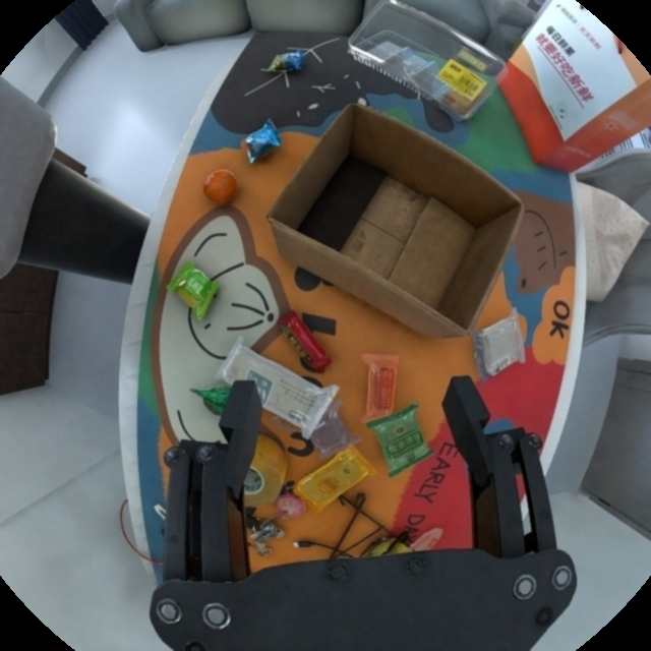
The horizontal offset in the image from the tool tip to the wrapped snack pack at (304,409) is 1.2 inches to the left.
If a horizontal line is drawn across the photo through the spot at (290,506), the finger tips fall above it.
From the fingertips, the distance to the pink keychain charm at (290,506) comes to 11.9 inches.
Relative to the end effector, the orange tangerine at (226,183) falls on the left.
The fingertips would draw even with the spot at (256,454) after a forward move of 3.1 inches.
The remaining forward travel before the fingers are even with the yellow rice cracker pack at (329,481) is 2.9 inches.
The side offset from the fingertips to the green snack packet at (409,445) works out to 3.3 inches to the right.
